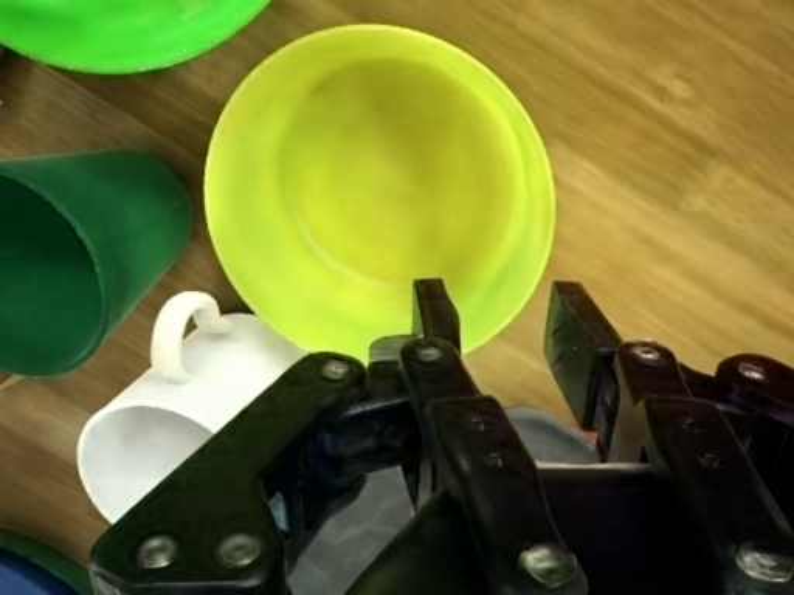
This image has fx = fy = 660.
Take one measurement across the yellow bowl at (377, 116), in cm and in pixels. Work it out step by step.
True size ≈ 12.0 cm
Opposite edges: (206, 215), (550, 171)
Size in the image = √((550 − 206)² + (215 − 171)²) = 347 px
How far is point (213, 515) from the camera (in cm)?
8.8
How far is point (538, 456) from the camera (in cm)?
27.9
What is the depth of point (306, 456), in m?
0.13
